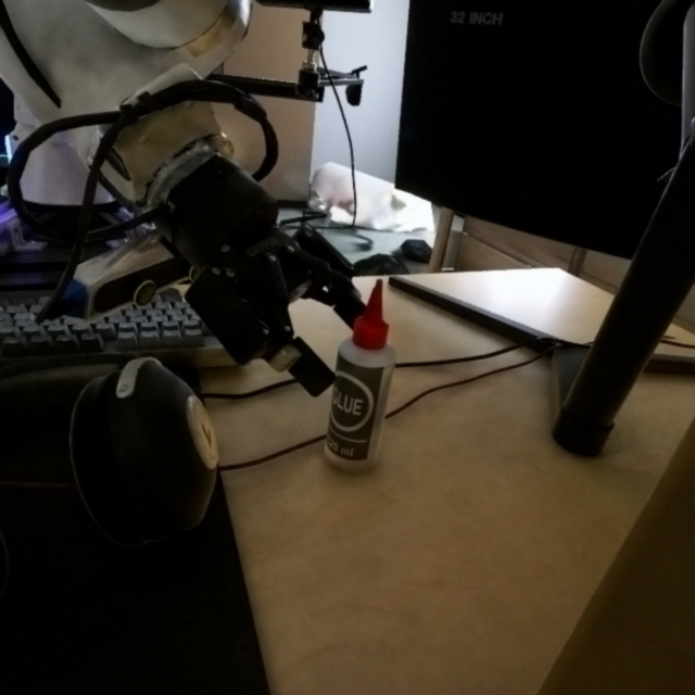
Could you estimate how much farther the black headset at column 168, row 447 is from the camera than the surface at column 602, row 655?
about 9.5 centimeters
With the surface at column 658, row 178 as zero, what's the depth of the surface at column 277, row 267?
about -16.4 centimeters
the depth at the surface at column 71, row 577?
about 28.1 centimeters
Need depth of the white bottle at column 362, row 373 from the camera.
about 34.2 centimeters
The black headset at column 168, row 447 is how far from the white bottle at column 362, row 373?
about 13.4 centimeters
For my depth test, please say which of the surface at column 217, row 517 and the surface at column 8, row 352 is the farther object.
the surface at column 8, row 352
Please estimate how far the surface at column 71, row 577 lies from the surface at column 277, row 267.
about 21.9 centimeters
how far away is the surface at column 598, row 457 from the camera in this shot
about 44.1 centimeters
